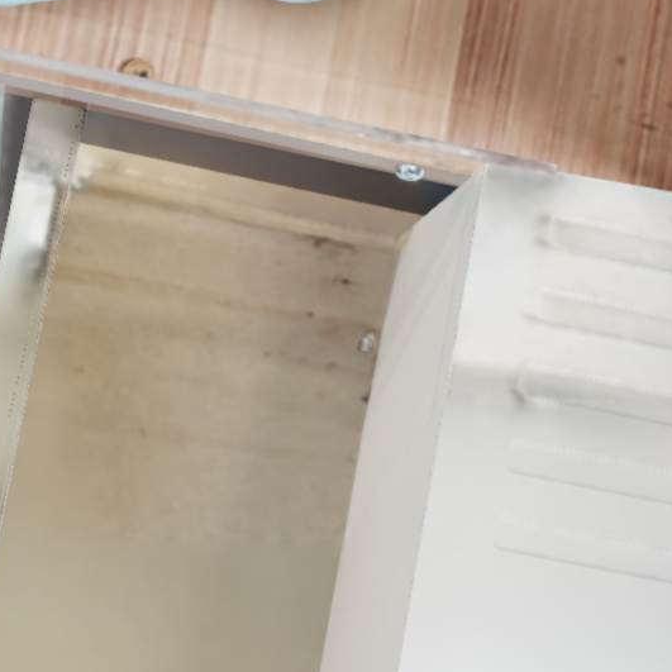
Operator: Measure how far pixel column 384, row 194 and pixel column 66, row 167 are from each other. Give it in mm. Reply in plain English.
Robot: The distance is about 85 millimeters.
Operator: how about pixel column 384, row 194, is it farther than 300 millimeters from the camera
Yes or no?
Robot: Yes
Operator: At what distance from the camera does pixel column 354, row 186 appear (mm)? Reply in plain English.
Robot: 550 millimeters, roughly.
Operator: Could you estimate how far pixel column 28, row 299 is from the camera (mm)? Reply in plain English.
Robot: The camera is 550 millimeters from pixel column 28, row 299.
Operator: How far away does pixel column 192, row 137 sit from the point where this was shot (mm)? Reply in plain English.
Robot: About 526 millimeters.
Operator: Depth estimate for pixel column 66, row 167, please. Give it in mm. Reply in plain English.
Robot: That's 556 millimeters.
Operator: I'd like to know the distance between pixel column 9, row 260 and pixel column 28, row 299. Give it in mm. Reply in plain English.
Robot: The distance is about 12 millimeters.
